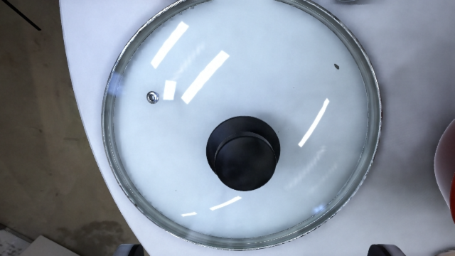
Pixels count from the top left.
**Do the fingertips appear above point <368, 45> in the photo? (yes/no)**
No

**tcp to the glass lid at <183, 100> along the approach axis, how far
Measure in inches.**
4.1 in

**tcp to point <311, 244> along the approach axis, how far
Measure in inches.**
5.1 in

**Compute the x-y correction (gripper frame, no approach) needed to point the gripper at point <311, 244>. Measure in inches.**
Right by 3.3 in, down by 5.4 in

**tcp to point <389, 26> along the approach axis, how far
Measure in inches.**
5.2 in

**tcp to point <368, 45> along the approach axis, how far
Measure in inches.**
5.2 in

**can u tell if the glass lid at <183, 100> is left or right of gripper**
Left

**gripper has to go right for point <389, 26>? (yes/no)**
Yes

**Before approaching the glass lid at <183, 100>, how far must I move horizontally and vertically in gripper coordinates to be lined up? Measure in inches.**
Left by 1.7 in, up by 1.3 in

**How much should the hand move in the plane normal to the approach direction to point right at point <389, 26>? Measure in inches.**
Right by 4.8 in, up by 3.4 in

